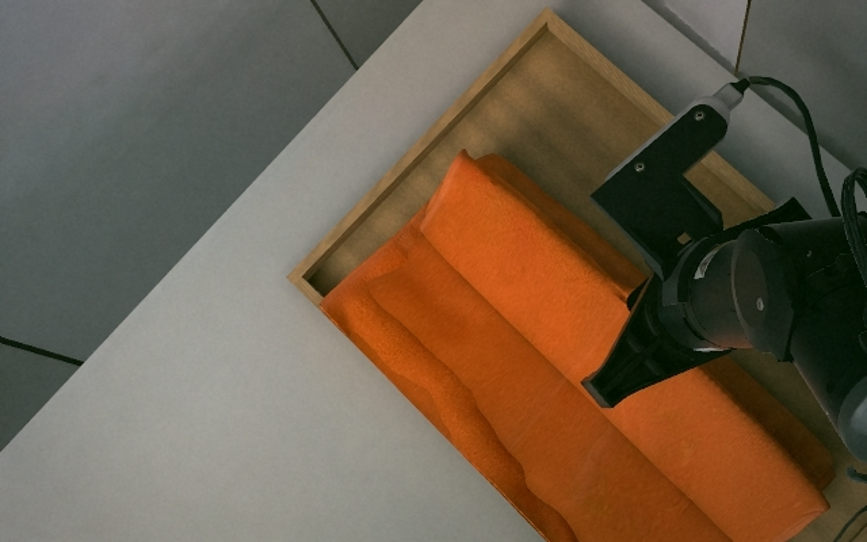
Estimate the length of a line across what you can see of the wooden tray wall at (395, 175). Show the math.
True size ≈ 27.0 cm
Endpoints: (292, 283), (553, 12)
Size in pixels = √((553 - 292)² + (283 - 12)²) = 376 px
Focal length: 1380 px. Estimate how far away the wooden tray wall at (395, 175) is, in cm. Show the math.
Depth = focal length · true size / size in pixels = 1380 · 27.0 / 376 = 99.1 cm
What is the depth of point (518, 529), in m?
0.954
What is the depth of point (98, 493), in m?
1.005
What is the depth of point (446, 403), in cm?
93.7
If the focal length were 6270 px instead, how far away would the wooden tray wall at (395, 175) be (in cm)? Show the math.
Depth = focal length · true size / size in pixels = 6270 · 27.0 / 376 = 450.2 cm
